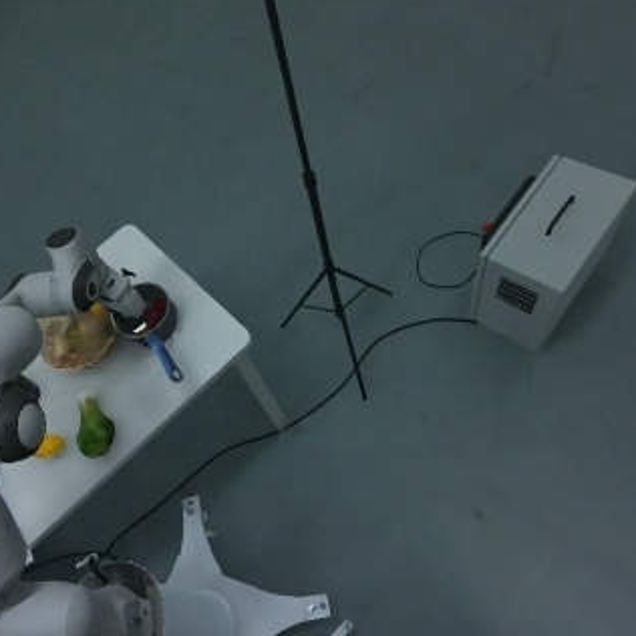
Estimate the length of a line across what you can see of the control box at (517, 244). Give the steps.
Real size ≈ 59.7 cm
Edge pixels: (469, 315), (574, 161)
Size in the image = √((574 − 469)² + (315 − 161)²) = 186 px
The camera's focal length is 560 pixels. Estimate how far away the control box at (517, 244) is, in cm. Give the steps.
Depth = focal length × real size / size in the image = 560 × 59.7 / 186 = 179.7 cm
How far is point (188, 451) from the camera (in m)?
2.14
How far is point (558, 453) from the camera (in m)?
1.82
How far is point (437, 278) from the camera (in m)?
2.22
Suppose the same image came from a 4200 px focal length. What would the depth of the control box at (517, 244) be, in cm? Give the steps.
Depth = focal length × real size / size in the image = 4200 × 59.7 / 186 = 1348.1 cm
